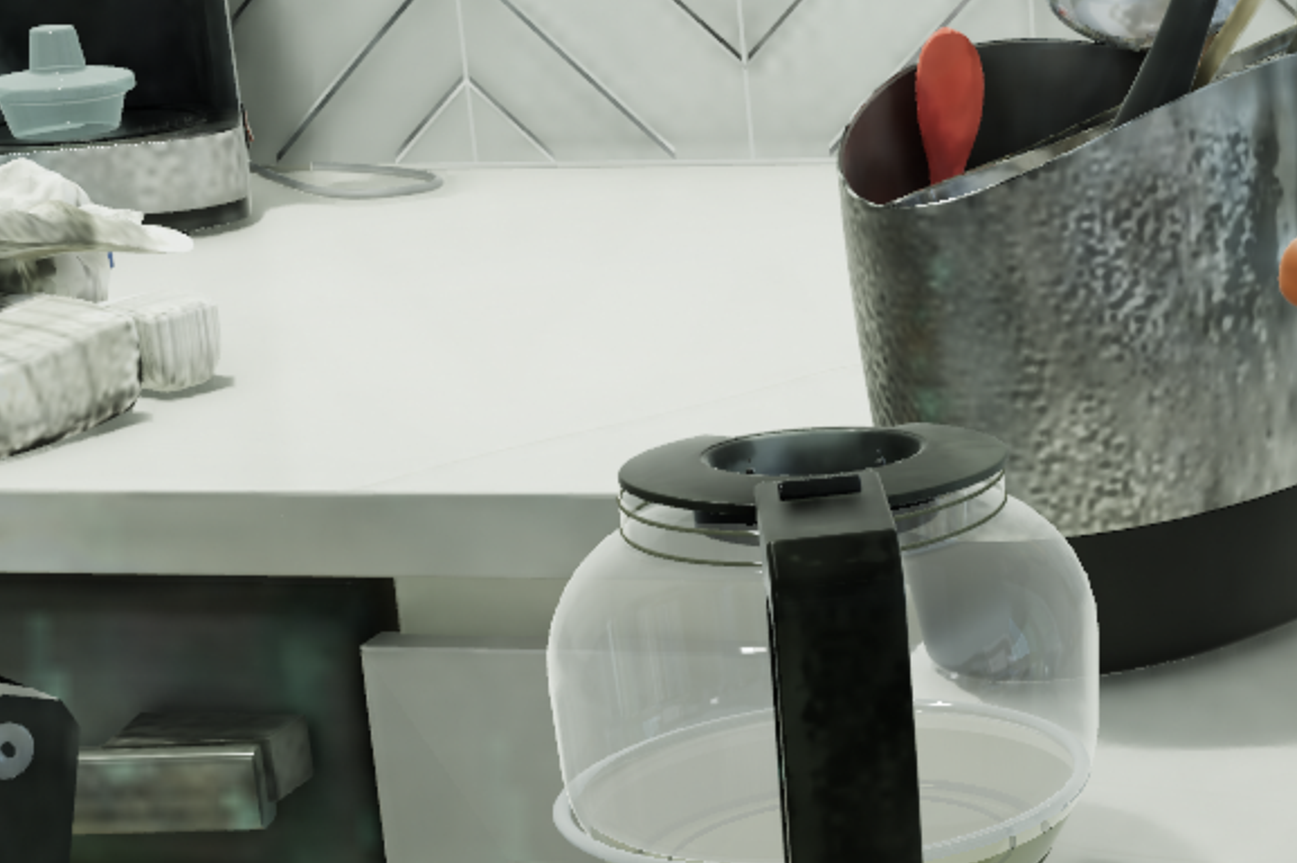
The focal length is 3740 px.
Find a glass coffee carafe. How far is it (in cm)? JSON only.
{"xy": [814, 603], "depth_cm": 77.1}
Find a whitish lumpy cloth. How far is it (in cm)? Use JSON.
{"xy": [64, 351], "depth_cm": 136.5}
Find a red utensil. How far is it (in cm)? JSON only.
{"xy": [940, 122], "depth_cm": 105.5}
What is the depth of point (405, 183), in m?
1.887
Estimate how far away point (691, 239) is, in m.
1.696
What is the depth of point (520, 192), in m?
1.843
